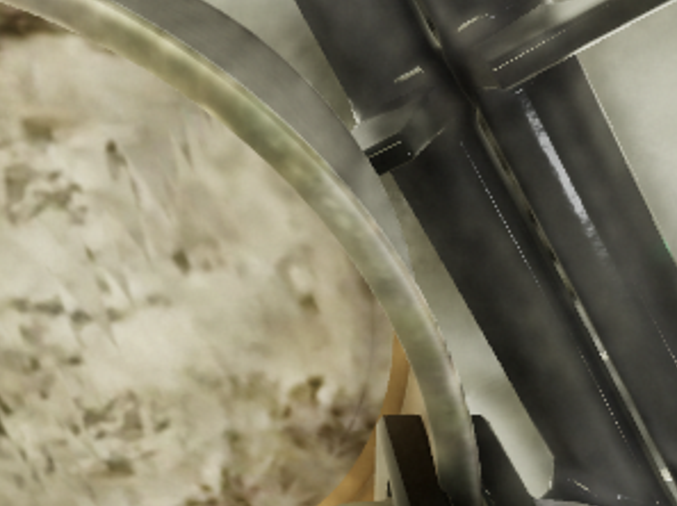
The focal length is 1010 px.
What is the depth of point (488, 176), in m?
0.215
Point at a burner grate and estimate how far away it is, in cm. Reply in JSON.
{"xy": [370, 60], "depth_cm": 20.8}
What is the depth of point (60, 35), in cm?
17.4
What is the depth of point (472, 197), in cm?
21.7
